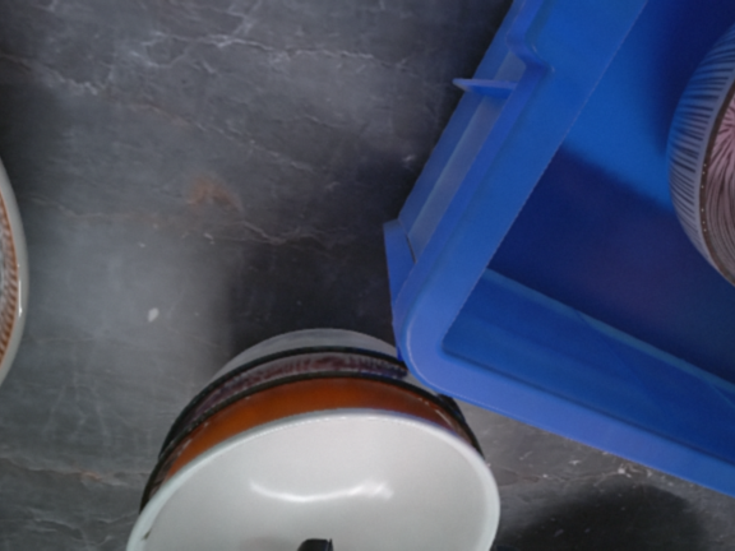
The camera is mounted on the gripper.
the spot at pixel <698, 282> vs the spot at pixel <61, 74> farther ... the spot at pixel <698, 282>
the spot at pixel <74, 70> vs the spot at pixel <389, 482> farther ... the spot at pixel <389, 482>
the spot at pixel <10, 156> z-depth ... 19 centimeters
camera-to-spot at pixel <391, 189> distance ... 21 centimeters
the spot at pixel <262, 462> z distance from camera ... 20 centimeters
